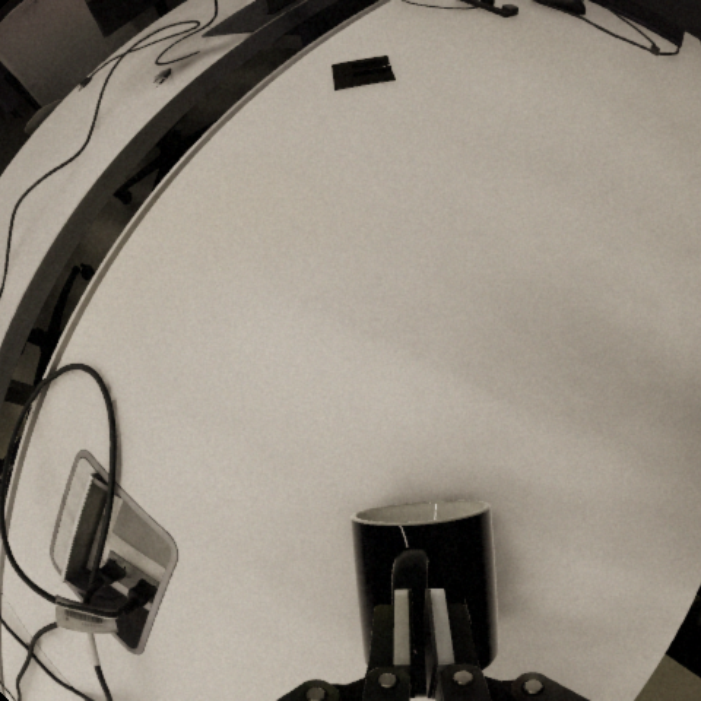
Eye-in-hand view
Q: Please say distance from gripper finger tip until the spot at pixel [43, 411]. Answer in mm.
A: 438 mm
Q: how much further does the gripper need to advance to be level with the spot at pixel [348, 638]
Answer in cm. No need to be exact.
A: 8 cm
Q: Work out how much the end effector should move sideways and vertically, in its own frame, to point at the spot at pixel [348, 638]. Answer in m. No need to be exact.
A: 0.05 m left, 0.13 m down
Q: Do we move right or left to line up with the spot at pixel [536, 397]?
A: right
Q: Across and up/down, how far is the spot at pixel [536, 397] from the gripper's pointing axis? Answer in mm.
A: 94 mm right, 46 mm up
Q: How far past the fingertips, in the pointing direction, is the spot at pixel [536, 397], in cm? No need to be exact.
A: 15 cm
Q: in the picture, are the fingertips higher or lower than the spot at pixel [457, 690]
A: higher
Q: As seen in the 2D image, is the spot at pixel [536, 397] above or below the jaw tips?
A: above
